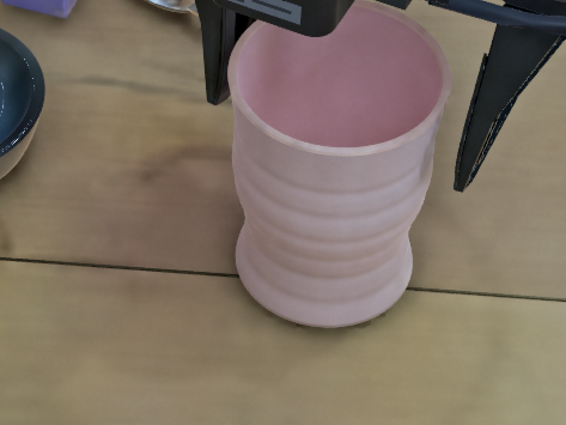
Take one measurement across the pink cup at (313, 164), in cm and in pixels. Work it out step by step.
True span ≈ 7.0 cm
Opposite edges: (233, 168), (433, 159)
Apparent span = √((433 − 233)² + (168 − 159)²) = 200 px
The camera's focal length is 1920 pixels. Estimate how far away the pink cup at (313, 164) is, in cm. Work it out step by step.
Depth = focal length × true span / apparent span = 1920 × 7.0 / 200 = 67.2 cm
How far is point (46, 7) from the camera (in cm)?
83.7
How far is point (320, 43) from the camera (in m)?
0.70
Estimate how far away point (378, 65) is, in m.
0.70
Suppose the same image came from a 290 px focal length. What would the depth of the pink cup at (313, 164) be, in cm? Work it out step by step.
Depth = focal length × true span / apparent span = 290 × 7.0 / 200 = 10.2 cm
